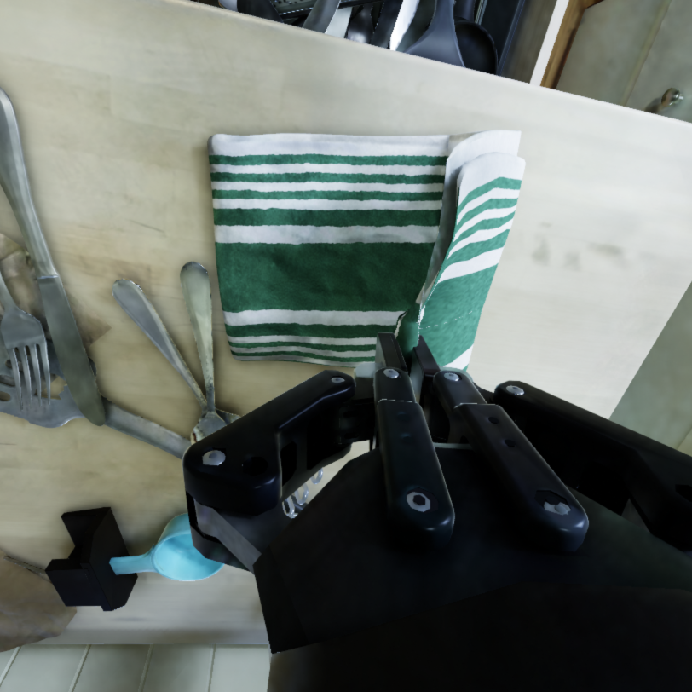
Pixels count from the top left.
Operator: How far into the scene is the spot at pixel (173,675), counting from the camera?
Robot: approx. 49cm
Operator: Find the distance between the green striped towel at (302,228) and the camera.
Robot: approx. 26cm
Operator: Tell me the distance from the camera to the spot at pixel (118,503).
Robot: approx. 36cm
